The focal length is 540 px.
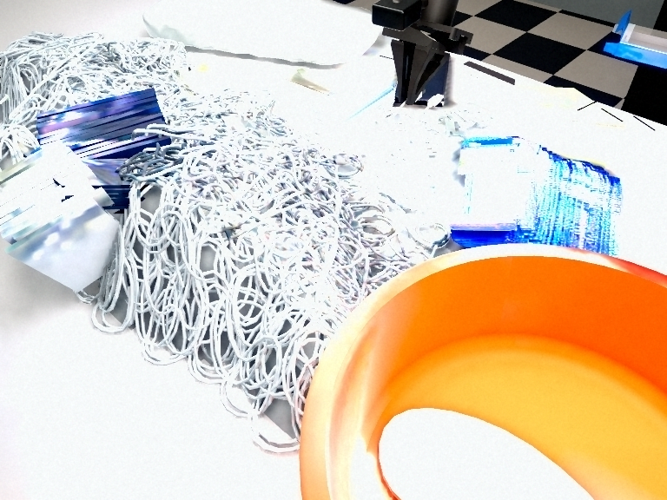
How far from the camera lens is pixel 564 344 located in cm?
48.4

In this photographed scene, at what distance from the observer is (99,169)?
1.742 feet

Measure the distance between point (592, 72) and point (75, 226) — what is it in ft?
7.751

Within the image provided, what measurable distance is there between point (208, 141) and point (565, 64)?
2247mm

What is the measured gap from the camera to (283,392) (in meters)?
0.450

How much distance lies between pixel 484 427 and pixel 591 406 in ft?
0.328

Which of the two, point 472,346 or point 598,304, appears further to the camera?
point 472,346

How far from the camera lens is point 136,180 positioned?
48.3cm

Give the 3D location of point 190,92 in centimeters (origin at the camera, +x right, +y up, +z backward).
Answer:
(-22.8, 25.1, -86.0)

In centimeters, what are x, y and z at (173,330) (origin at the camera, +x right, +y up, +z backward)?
(-15.5, -7.8, -52.2)

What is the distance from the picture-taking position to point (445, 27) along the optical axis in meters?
0.628

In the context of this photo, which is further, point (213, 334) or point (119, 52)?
point (119, 52)

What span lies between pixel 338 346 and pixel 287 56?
0.663 m

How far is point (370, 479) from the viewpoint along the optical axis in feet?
1.357

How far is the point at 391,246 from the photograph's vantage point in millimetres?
584

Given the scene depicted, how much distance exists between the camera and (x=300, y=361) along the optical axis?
448 mm

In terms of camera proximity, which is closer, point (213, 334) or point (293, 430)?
point (293, 430)
